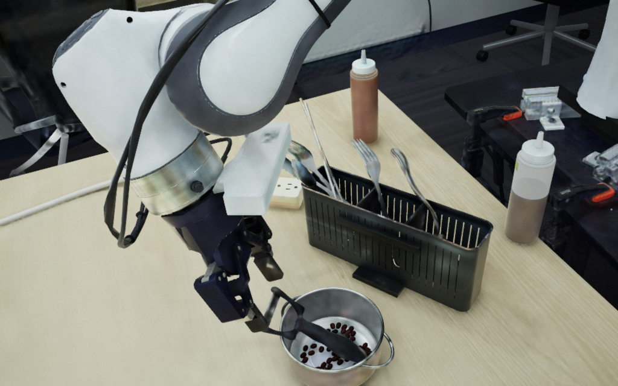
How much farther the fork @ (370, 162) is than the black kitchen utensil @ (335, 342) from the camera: 4.0 inches.
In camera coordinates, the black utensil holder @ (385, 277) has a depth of 30.4 inches.
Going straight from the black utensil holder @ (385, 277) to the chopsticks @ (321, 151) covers 7.8 inches.
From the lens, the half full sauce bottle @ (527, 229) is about 31.0 inches away.
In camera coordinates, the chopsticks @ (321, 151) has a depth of 31.5 inches.
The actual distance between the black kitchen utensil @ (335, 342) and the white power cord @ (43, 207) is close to 23.3 inches.
